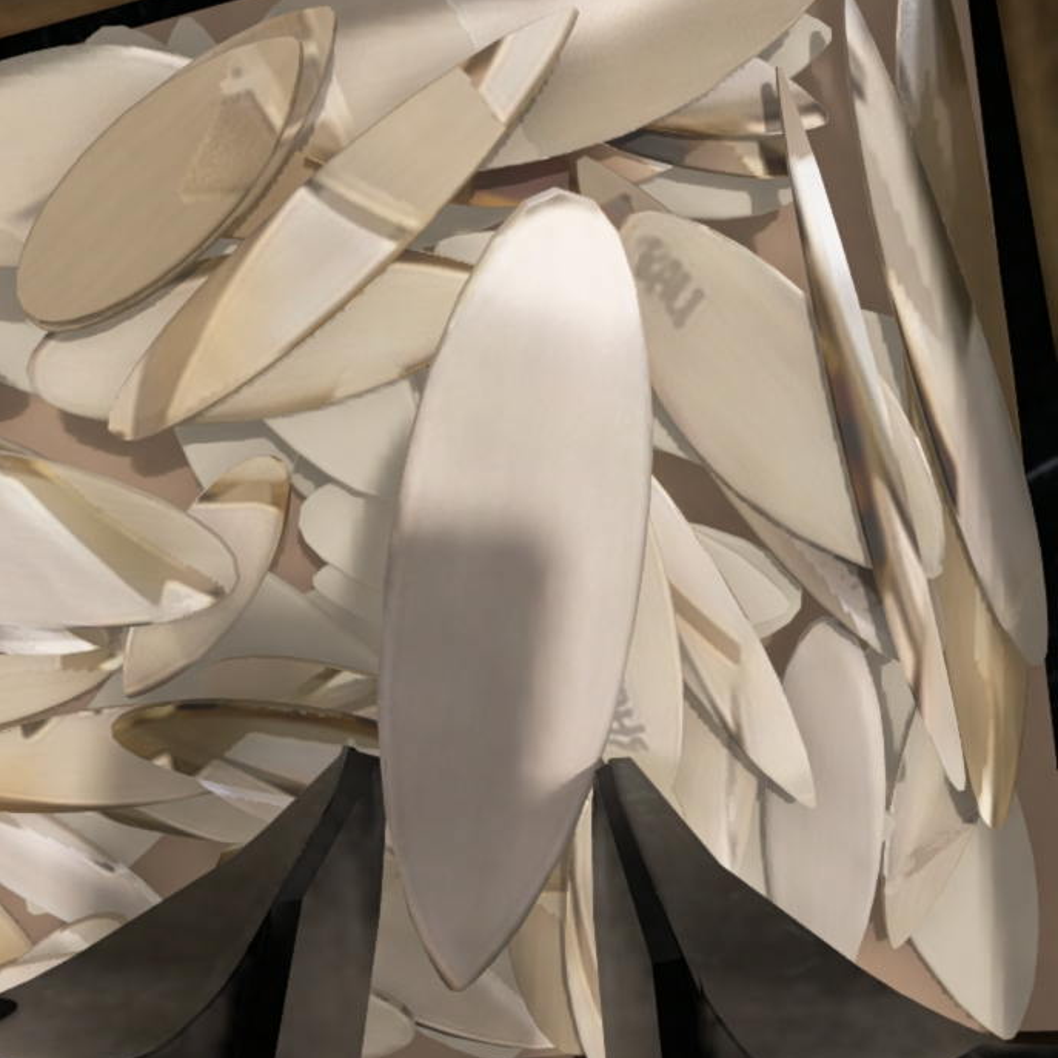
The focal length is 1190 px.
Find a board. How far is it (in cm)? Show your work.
Pixel: (481, 715)
Edge pixels: (385, 572), (637, 609)
Apparent size = √((637 - 385)² + (609 - 572)²) = 255 px
Actual size ≈ 3.0 cm
Depth = focal length · actual size / apparent size = 1190 · 3.0 / 255 = 14.0 cm
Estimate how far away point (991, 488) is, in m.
0.22
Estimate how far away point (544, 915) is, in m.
0.26
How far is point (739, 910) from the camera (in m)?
0.10
